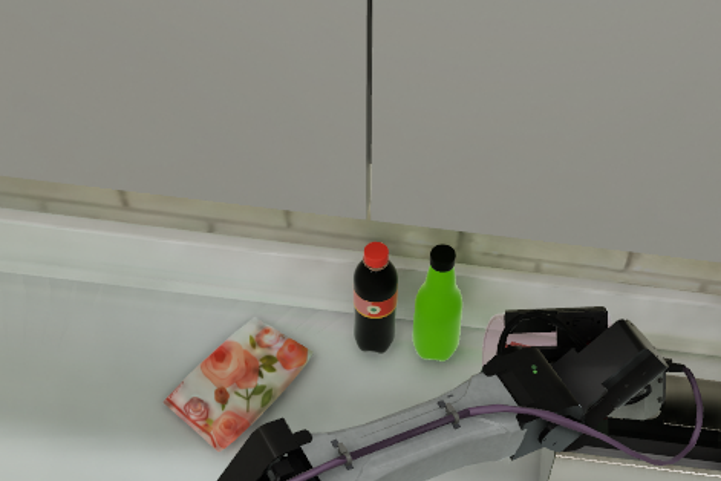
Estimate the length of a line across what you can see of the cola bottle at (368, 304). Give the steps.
Actual size ≈ 5.2 cm
Edges: (353, 304), (396, 304)
Size in the image = 396 - 353 = 43 px
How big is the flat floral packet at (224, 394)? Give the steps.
Actual size ≈ 17.1 cm
Edges: (192, 427), (284, 334)
Size in the image = √((284 - 192)² + (427 - 334)²) = 131 px
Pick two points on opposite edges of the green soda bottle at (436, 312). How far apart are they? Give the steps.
Actual size ≈ 5.8 cm
Edges: (415, 311), (462, 315)
Size in the image = √((462 - 415)² + (315 - 311)²) = 47 px
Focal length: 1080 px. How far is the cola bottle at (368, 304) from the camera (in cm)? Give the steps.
Depth = focal length × actual size / size in the image = 1080 × 5.2 / 43 = 130.6 cm
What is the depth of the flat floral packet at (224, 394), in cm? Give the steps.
Depth = focal length × actual size / size in the image = 1080 × 17.1 / 131 = 141.0 cm
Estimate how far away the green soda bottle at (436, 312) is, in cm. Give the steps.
Depth = focal length × actual size / size in the image = 1080 × 5.8 / 47 = 133.3 cm
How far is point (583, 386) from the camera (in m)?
0.931
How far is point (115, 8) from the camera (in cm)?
60.5
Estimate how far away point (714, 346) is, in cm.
145.7
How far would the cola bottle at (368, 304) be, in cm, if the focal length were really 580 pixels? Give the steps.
Depth = focal length × actual size / size in the image = 580 × 5.2 / 43 = 70.1 cm
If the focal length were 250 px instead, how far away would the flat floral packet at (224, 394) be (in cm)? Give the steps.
Depth = focal length × actual size / size in the image = 250 × 17.1 / 131 = 32.6 cm
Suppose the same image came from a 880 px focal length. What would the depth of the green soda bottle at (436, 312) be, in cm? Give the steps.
Depth = focal length × actual size / size in the image = 880 × 5.8 / 47 = 108.6 cm
